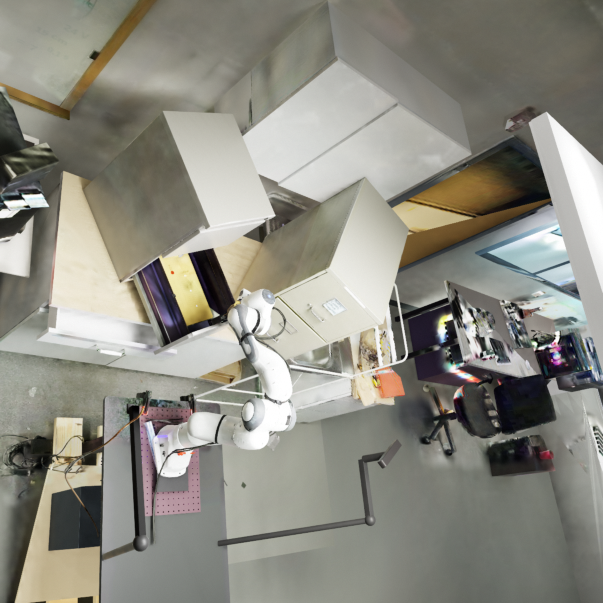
### Work out how far pixel column 334, row 51 is from the camera's viewpoint. Answer in a sentence.
That's 2.13 m.

### Compute the depth of the orange case seen at column 395, row 387 in camera coordinates. Answer in a sentence.
The depth is 3.74 m.

### How distant is the orange case seen at column 395, row 387 from pixel column 334, row 51? Tell me briefly.
About 2.26 m.

### Do you think pixel column 281, row 454 or pixel column 305, row 155 is closer to the camera? Answer in a sentence.
It's pixel column 305, row 155.

